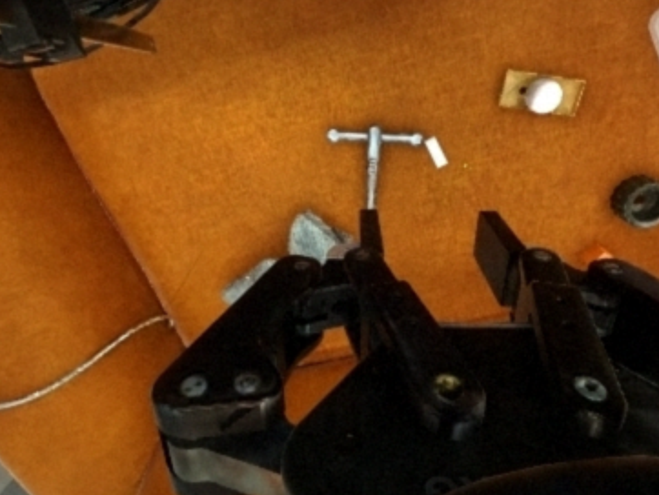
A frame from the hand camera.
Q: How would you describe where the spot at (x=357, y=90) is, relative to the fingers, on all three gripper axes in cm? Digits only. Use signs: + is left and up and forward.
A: 2.6, 1.8, 34.2
